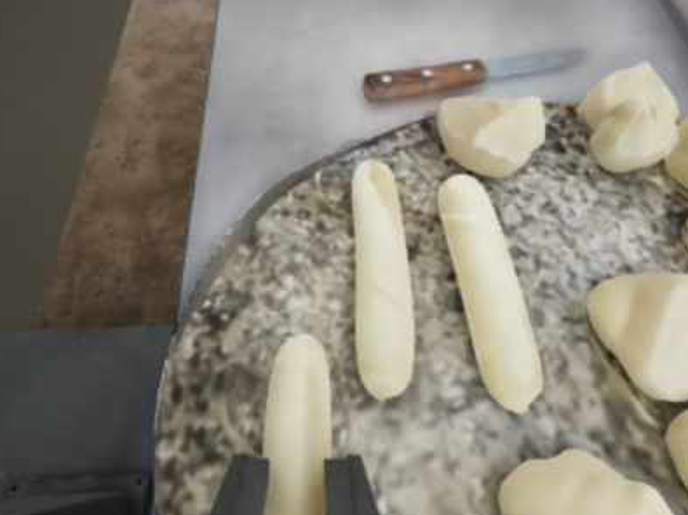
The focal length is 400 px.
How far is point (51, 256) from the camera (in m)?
1.15
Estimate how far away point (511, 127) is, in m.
0.23
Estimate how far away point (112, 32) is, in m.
1.67
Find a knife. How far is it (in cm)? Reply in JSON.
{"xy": [394, 80], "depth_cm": 29.1}
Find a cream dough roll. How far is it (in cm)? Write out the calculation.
Pixel: (467, 228)
Edges: (461, 174), (522, 413)
Size in the image = sqrt((522 - 461)^2 + (413 - 174)^2) = 247 px
Actual size ≈ 11.3 cm
Distance from the camera = focal length * actual size / size in the image = 400 * 11.3 / 247 = 18.3 cm
